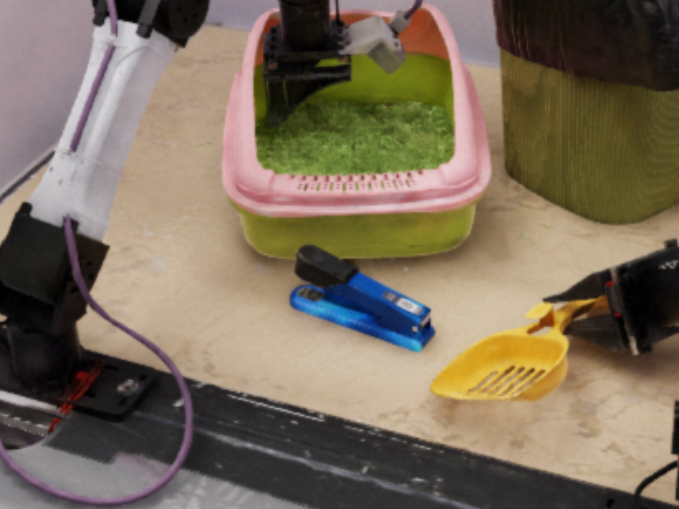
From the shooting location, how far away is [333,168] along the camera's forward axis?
1459 mm

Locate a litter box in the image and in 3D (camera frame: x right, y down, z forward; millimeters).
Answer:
[454,222], at (118, -33, 1317)

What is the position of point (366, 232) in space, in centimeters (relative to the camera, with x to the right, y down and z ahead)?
(2.8, -2.3, 130.9)

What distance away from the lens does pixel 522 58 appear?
53.28 inches

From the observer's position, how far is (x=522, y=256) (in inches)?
53.09

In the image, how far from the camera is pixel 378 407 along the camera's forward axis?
116.7cm

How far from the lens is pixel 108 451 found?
1119mm

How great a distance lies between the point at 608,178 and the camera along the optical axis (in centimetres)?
135.0

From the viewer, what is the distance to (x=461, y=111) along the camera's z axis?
4.453 feet

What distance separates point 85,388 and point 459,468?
0.341 metres

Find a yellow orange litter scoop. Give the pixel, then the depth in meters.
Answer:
(509,355), 1.201 meters

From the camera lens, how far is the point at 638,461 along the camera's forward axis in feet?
3.614

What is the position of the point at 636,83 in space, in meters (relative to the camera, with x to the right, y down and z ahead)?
(0.288, -0.166, 1.234)
